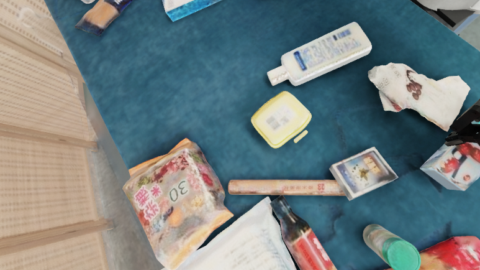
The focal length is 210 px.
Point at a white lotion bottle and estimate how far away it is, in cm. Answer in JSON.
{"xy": [323, 61], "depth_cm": 41.2}
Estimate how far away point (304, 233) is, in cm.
33.0
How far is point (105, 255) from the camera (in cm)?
107.0
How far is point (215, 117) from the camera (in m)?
0.45
